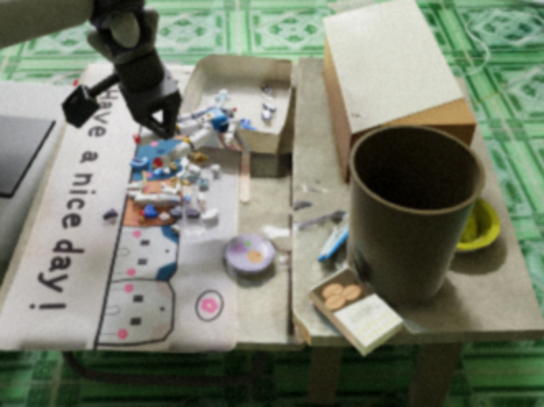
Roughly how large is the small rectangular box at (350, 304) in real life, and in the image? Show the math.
Actual size ≈ 10.0 cm
Edge pixels: (325, 280), (386, 340)
Size in pixels = √((386 - 325)² + (340 - 280)²) = 86 px
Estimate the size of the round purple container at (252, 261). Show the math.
Actual size ≈ 6.7 cm
Edge pixels: (223, 254), (274, 254)
Size in pixels = 274 - 223 = 51 px
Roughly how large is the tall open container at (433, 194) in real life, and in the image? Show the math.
Actual size ≈ 21.2 cm
Edge pixels: (414, 303), (417, 125)
Size in pixels = √((417 - 414)² + (303 - 125)²) = 178 px
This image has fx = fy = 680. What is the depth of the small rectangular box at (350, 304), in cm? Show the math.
Depth = focal length × actual size / size in pixels = 680 × 10.0 / 86 = 79.1 cm
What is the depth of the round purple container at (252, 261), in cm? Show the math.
Depth = focal length × actual size / size in pixels = 680 × 6.7 / 51 = 89.3 cm
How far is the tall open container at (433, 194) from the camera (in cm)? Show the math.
Depth = focal length × actual size / size in pixels = 680 × 21.2 / 178 = 81.0 cm
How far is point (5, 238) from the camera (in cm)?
102.0
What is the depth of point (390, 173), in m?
0.84
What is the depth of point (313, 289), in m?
0.82
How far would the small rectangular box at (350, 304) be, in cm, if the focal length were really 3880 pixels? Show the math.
Depth = focal length × actual size / size in pixels = 3880 × 10.0 / 86 = 451.2 cm
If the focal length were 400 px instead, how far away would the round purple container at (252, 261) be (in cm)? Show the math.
Depth = focal length × actual size / size in pixels = 400 × 6.7 / 51 = 52.5 cm
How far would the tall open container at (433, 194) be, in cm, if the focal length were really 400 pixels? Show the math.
Depth = focal length × actual size / size in pixels = 400 × 21.2 / 178 = 47.6 cm
